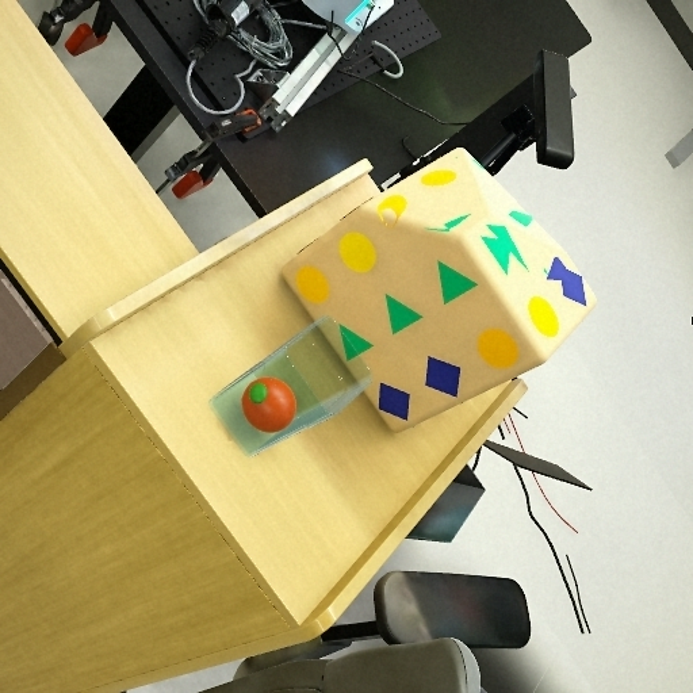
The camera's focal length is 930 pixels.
the dark grey slab at (523, 463) or the grey cable at (260, 54) nearer camera:
The grey cable.
the spot at (326, 210) distance to camera:
35 in.
the spot at (3, 422) distance from viewpoint:
31 in.
estimated depth of the spot at (421, 437):
33 in.
farther object (the spot at (33, 563) | the spot at (486, 538)):
The spot at (486, 538).
the spot at (10, 336) camera range:
28 in.
the spot at (148, 19) distance from lens:
50 in.
direct distance the grey cable at (260, 54)–the spot at (3, 422):
30 in.
